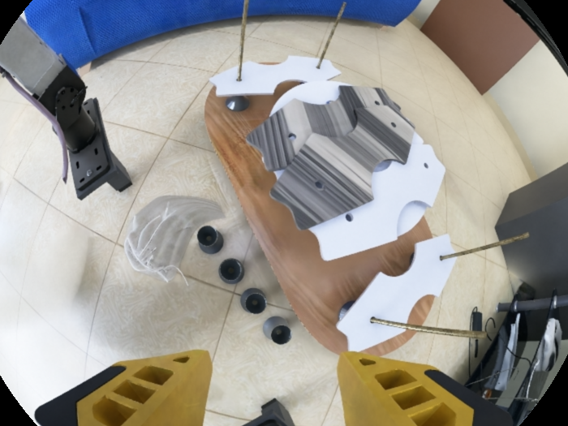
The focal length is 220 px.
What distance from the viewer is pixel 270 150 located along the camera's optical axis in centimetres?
26.0

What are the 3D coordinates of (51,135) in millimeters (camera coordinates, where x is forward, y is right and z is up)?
(411, -765, 255)

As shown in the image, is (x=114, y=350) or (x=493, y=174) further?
(x=493, y=174)

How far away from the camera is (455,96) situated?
37.43 inches

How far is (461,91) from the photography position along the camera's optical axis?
1.03 metres

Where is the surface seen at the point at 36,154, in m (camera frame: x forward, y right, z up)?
(0.381, -0.805, 0.188)

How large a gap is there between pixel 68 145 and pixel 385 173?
49.3 cm

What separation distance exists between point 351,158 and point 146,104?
0.60 m

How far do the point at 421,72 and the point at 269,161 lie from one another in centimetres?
127.1

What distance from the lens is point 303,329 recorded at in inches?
16.85

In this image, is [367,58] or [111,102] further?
[367,58]

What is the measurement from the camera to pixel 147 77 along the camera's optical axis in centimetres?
54.1

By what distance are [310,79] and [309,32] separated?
66.5 centimetres

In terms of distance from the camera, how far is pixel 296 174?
25.1cm

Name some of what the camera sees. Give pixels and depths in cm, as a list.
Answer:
- dark hourglass-shaped spool (237, 267): 38.7 cm
- white base panel (264, 83): 38.1 cm
- grey hourglass-shaped spool (271, 324): 40.5 cm
- grey striped panel (326, 116): 29.7 cm

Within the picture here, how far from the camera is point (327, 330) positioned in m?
0.34

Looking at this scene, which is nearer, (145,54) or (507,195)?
(145,54)

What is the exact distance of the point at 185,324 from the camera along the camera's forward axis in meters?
0.38
